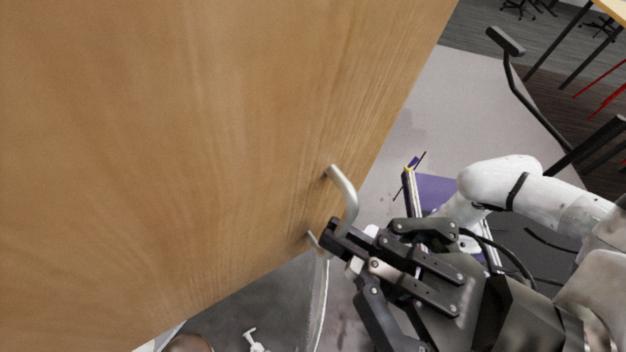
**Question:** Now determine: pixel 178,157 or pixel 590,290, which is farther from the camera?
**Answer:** Pixel 590,290, it's more distant.

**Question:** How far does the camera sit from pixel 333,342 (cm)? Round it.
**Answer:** I'd estimate 152 cm.

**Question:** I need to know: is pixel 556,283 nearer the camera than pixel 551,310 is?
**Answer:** no

